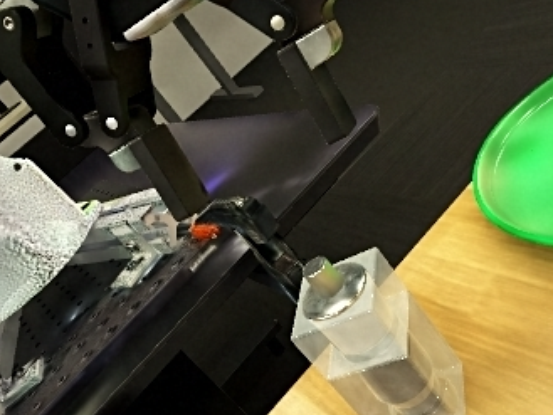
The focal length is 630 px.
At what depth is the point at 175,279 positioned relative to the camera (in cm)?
52.5

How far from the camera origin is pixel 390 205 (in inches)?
73.09

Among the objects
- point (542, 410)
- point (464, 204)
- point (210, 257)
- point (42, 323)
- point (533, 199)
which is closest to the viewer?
point (542, 410)

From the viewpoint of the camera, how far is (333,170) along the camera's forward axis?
0.549 m

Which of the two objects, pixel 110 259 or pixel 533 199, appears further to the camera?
pixel 110 259

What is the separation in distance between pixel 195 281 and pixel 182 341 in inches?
2.03

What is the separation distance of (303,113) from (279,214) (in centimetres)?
18.7

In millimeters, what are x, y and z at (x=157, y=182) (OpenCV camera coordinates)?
(-47, -10, 249)

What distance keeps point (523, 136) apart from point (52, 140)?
971 millimetres

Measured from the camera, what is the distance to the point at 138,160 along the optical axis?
248 millimetres

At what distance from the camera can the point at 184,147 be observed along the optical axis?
857 millimetres

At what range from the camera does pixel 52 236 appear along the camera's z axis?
559mm

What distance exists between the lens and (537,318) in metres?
0.282

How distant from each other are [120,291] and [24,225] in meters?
0.098

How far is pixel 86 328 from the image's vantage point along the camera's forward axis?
0.548 m

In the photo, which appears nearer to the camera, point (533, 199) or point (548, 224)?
point (548, 224)

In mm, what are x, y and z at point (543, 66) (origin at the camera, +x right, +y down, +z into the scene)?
(825, -436, 1930)

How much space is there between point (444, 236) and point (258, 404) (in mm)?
1267

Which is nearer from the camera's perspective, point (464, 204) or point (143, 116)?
point (143, 116)

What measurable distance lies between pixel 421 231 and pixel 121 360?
50.46 inches

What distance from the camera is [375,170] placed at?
6.818 feet

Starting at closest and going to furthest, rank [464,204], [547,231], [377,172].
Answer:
1. [547,231]
2. [464,204]
3. [377,172]

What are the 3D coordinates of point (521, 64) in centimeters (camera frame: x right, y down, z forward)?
(79.3, -46.2, 202.2)
